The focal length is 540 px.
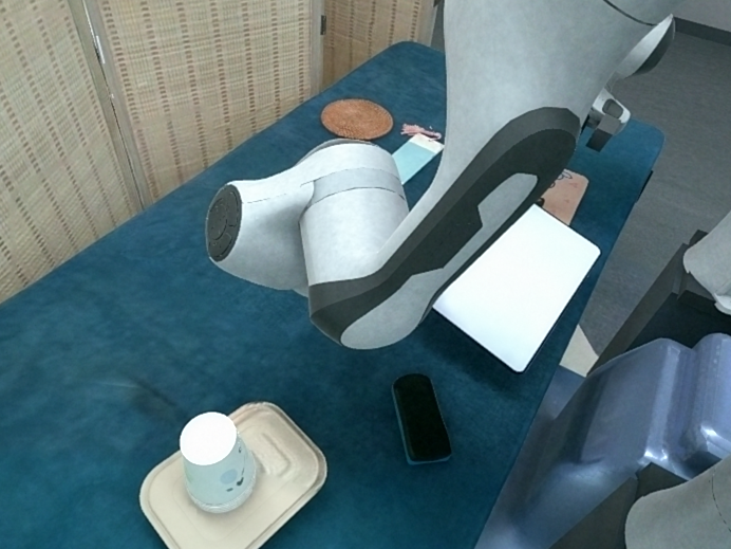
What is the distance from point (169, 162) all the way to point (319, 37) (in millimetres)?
437

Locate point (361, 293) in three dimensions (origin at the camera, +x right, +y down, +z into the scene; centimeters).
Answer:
(-0.3, 1.4, 38.8)

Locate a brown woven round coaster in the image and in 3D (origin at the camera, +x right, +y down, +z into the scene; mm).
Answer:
(355, 123), at (-21, -318, 1134)

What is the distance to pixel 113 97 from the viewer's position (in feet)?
3.329

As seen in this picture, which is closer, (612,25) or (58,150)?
(612,25)

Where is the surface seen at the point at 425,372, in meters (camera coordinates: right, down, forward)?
(0.081, 0.134, 0.742)

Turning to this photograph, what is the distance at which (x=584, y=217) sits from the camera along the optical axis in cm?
100.3

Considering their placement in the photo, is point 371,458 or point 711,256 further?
point 711,256

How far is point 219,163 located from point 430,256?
29.68 inches

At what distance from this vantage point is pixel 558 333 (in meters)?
0.812

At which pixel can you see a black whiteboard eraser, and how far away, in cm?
(415, 388), 69.4 cm

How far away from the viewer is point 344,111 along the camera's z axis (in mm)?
1161

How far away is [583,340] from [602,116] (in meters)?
0.959

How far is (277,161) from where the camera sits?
1.030m

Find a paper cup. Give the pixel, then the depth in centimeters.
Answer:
[212,449], 49.3 centimeters

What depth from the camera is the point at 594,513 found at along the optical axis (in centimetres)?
74.3

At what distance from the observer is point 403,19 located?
143.5 cm

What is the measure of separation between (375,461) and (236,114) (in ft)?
2.846

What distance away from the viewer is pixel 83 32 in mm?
910

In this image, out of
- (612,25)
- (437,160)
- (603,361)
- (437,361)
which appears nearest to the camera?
(612,25)
